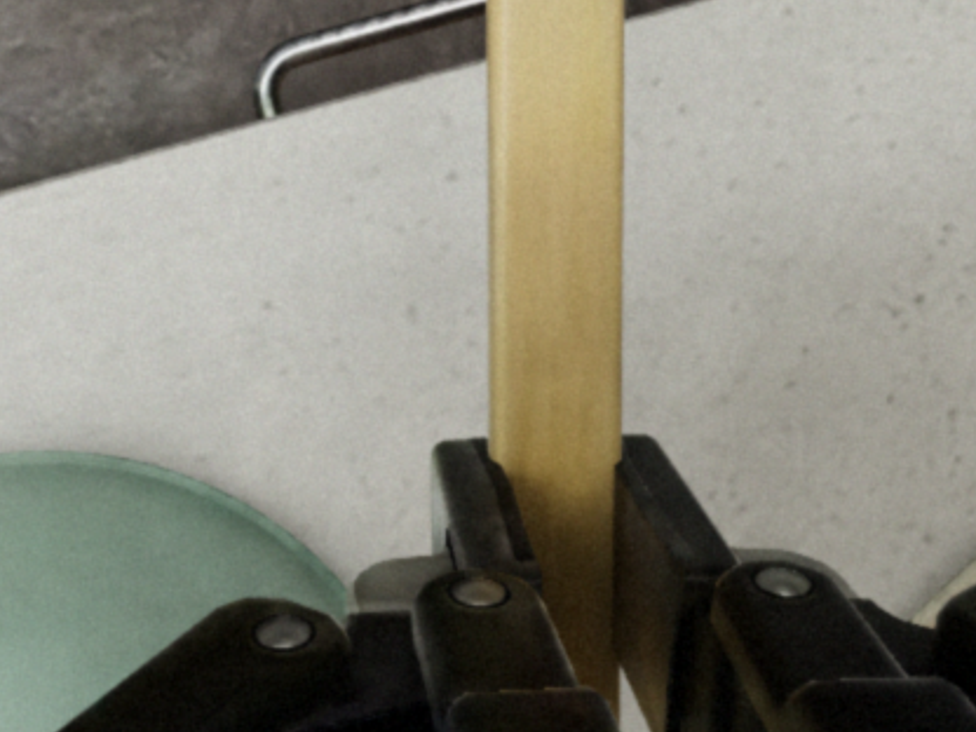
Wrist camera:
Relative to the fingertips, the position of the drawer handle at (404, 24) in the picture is higher.
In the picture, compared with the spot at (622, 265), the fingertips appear lower.
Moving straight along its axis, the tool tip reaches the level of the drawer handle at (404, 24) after 246mm.
